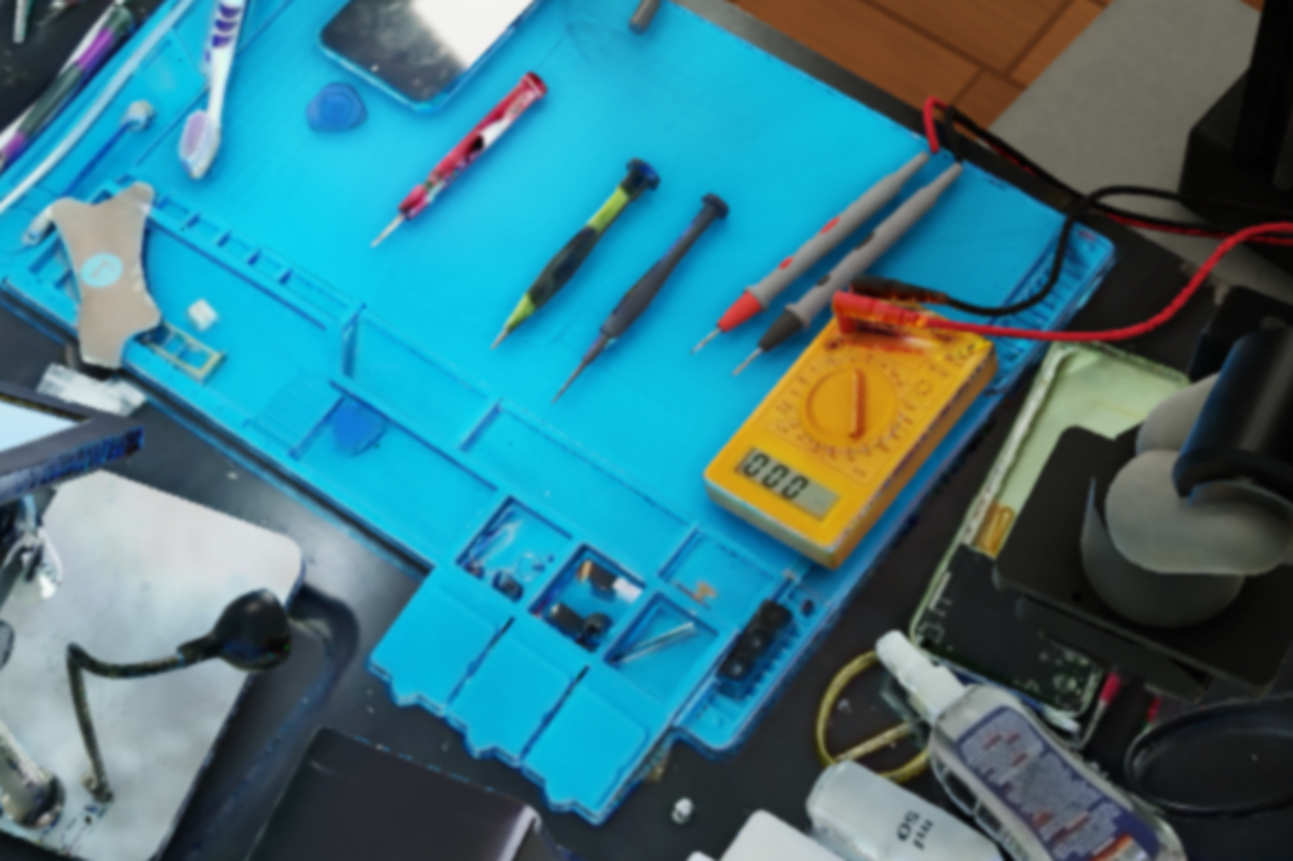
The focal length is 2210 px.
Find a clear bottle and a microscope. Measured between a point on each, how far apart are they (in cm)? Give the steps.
Clear bottle: at (1008, 764), depth ≈ 85.5 cm
Microscope: at (56, 749), depth ≈ 90.3 cm
Offset across the image ≈ 38.2 cm
Depth offset = 90.3 - 85.5 = 4.8 cm
Distance = sqrt(offset across the image^2 + depth offset^2) = sqrt(38.2^2 + 4.8^2) = 38.5 cm
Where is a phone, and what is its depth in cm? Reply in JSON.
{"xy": [408, 1], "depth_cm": 104.7}
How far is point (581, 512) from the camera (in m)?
0.94
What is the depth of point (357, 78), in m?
1.04
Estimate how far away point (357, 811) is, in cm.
74.2
